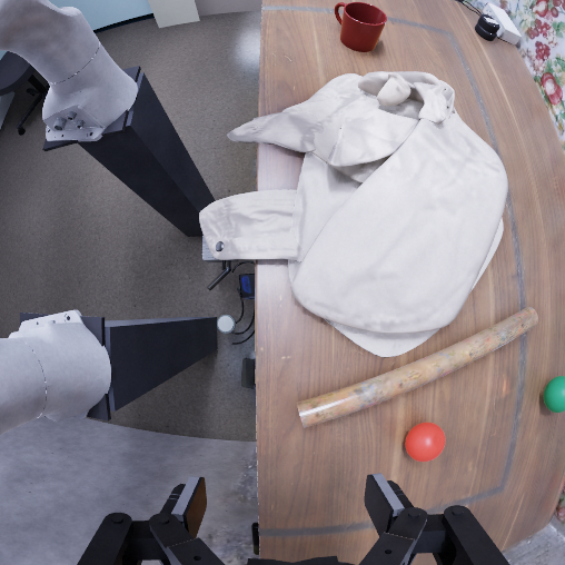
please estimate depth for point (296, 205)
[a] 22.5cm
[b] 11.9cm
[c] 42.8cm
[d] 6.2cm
c
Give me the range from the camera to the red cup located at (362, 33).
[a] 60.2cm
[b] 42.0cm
b
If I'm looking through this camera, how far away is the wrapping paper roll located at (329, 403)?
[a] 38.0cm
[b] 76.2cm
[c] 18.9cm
a
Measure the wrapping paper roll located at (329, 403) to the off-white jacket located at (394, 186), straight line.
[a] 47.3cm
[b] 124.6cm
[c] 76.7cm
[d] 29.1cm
d
